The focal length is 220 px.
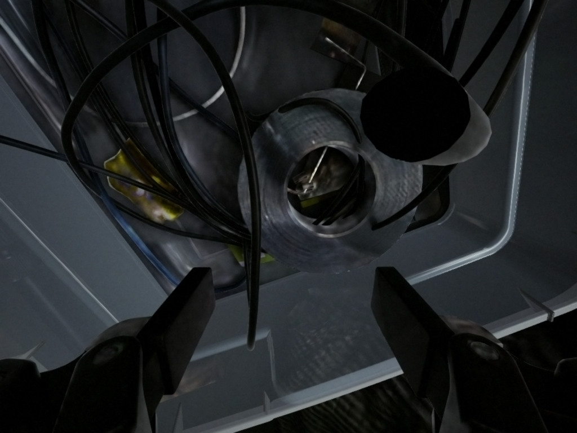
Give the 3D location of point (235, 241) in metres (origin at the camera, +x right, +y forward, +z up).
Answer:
(-0.060, 0.252, -0.028)

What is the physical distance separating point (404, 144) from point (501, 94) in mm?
143

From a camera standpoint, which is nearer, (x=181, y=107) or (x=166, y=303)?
(x=166, y=303)

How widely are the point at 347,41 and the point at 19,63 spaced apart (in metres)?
0.268

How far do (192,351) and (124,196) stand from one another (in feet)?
0.696

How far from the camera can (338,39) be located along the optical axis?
198mm

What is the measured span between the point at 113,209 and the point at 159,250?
64 mm

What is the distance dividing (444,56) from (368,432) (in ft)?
1.128

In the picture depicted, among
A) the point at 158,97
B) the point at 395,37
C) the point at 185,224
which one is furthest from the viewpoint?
the point at 185,224

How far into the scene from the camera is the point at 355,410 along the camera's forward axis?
0.730 feet

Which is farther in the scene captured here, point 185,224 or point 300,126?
point 185,224

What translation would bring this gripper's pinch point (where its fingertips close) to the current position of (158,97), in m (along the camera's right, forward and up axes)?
(-0.089, 0.051, 0.108)

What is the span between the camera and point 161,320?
2.43 inches

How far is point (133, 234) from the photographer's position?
22.2 centimetres

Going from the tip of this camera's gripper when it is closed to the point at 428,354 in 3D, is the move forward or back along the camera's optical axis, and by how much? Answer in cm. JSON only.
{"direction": "back", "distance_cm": 4.4}

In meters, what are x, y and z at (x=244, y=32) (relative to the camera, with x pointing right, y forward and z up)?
(-0.036, 0.182, 0.149)

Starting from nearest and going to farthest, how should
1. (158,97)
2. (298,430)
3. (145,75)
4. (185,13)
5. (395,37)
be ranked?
(395,37), (185,13), (158,97), (145,75), (298,430)

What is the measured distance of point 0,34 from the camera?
17.0cm

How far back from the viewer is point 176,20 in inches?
4.29

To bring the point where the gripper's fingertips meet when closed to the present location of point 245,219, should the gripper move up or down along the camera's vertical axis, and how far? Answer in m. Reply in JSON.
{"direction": "up", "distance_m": 0.025}

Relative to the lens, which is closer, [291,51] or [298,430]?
[291,51]

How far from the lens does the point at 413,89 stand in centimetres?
1.6

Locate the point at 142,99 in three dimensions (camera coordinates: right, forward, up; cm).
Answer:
(-9.8, 15.0, 7.8)

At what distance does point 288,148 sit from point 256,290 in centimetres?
10.8

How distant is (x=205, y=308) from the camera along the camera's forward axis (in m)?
0.086

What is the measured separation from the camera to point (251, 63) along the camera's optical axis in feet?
0.651

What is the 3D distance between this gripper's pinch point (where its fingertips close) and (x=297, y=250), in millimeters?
101
